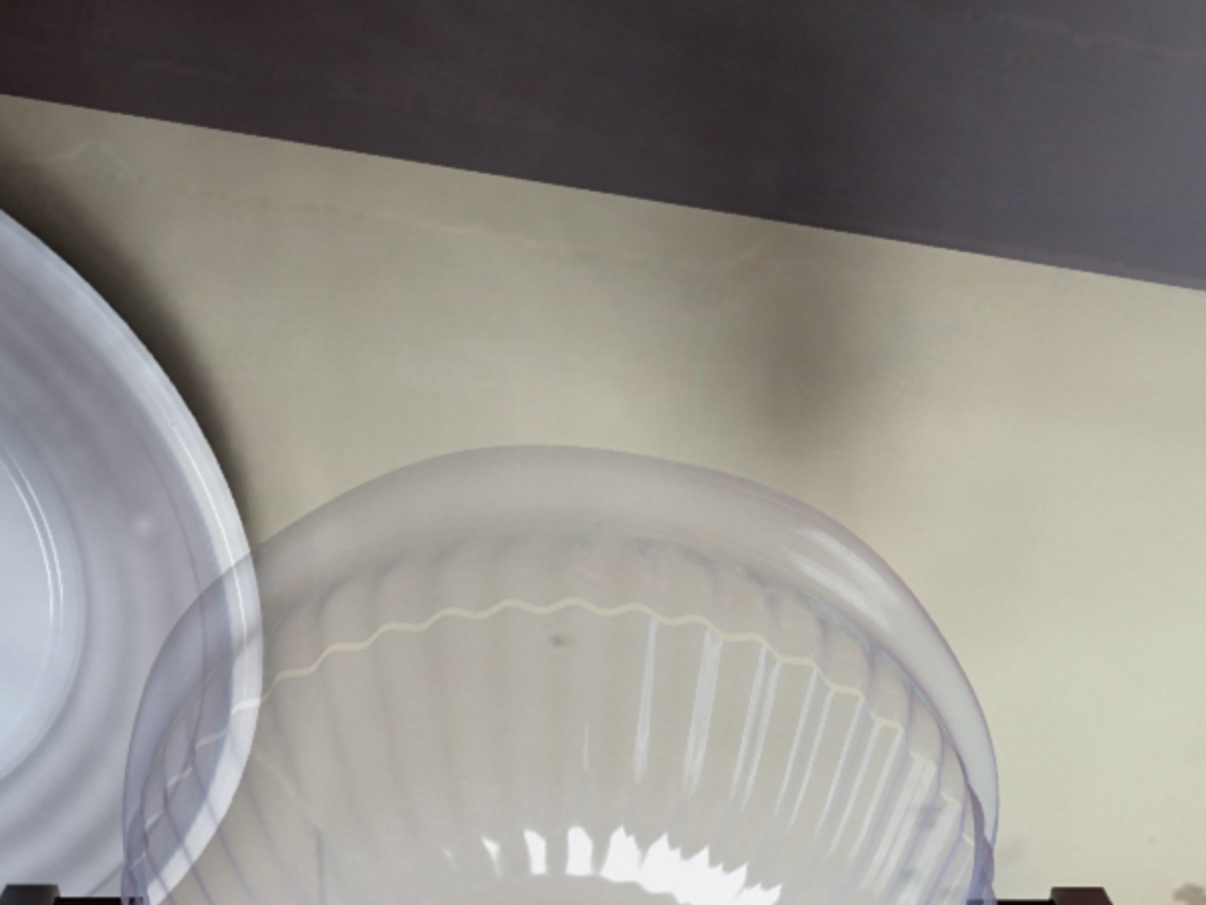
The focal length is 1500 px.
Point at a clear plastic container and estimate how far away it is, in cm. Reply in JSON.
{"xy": [813, 875], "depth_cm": 10.8}
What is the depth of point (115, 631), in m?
0.185
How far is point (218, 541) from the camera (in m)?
0.168
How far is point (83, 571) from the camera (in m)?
0.183
